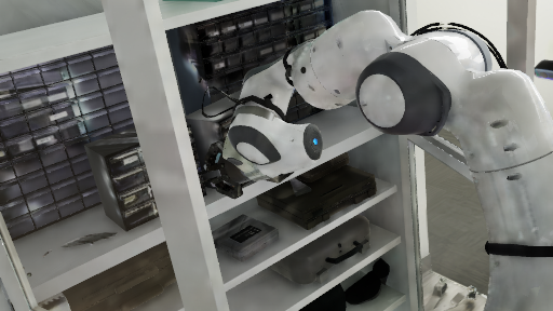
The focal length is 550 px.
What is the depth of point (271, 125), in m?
0.997
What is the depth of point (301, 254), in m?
1.724
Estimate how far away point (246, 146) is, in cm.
100.2
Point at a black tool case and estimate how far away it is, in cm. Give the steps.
Position in the image: (341, 190)
Endpoints: (278, 214), (367, 172)
Size in the image = √((367 − 278)² + (214 − 172)²) = 98 px
Real size ≈ 32.6 cm
Distance = focal length × real size ÷ size in the image = 550 × 32.6 ÷ 98 = 183.0 cm
